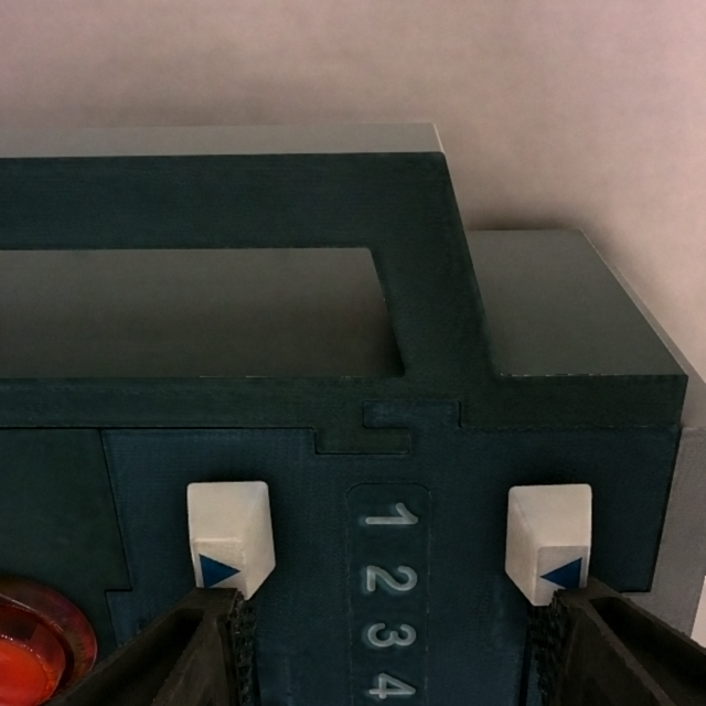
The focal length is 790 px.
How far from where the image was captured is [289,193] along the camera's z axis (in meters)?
0.117

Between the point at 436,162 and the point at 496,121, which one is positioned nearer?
the point at 436,162

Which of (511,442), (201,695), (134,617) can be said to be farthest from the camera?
(134,617)

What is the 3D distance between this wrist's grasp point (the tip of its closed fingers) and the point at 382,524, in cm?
1.3

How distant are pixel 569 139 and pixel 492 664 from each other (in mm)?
122

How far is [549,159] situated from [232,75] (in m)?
0.080

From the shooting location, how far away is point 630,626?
0.404 feet

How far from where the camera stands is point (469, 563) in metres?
0.149

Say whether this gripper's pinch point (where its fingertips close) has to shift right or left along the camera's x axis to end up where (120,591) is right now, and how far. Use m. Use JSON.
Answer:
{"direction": "left", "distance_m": 0.053}

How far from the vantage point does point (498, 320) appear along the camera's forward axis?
0.488 ft

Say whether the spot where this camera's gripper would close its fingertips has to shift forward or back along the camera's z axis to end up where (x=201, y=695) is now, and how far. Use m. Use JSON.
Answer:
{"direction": "back", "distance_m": 0.037}

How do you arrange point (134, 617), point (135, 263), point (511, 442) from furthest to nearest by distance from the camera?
point (135, 263), point (134, 617), point (511, 442)

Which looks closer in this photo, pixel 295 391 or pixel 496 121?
pixel 295 391

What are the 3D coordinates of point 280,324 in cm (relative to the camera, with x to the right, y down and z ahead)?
(-1.4, -0.5, 14.9)

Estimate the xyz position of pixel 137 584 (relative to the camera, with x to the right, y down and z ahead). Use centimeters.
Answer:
(-4.2, 4.5, 15.3)

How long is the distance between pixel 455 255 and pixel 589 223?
9.4 cm

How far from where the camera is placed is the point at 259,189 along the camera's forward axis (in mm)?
117

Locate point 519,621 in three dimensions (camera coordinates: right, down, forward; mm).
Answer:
(33, 53, 155)

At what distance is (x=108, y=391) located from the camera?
0.436ft

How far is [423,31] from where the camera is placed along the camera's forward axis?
18.1cm

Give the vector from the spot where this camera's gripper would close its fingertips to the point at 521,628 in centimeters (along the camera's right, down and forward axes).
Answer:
(2.6, 1.1, 0.8)

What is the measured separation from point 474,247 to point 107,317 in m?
0.085

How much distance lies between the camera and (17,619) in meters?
0.151

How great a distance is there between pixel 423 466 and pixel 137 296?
0.229 feet

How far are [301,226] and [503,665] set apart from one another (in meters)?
0.101

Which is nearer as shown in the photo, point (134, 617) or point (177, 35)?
point (134, 617)

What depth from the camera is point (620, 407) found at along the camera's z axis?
0.432 feet
